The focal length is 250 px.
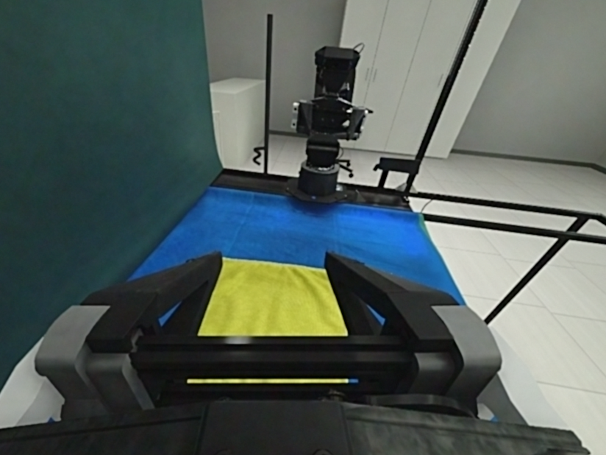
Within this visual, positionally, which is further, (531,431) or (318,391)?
(318,391)

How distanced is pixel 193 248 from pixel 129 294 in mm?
560

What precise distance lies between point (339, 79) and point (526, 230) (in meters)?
0.742

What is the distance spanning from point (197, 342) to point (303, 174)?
0.747 meters

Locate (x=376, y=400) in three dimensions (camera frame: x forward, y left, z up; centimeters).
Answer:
(6.9, -2.0, -4.8)

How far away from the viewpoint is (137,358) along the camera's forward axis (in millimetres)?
70

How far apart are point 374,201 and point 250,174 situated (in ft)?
1.576

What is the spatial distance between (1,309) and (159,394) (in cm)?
38.5

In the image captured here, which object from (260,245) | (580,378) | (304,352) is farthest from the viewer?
(580,378)

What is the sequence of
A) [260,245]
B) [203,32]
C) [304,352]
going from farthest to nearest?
[203,32] > [260,245] > [304,352]

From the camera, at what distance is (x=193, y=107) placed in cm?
72.8

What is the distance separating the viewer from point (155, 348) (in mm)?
76

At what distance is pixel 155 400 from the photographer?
83 millimetres

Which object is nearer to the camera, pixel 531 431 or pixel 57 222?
pixel 531 431

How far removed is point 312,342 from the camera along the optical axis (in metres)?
0.081

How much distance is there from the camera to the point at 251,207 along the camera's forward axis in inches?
31.34

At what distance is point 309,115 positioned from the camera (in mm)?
497

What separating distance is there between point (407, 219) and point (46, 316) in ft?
2.887

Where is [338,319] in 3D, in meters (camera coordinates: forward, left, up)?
(0.478, -0.065, -0.178)

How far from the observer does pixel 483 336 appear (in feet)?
0.260

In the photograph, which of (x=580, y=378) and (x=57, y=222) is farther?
(x=580, y=378)

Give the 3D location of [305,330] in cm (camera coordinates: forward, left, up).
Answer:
(44.6, -0.2, -19.1)

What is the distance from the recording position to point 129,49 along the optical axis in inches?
18.25
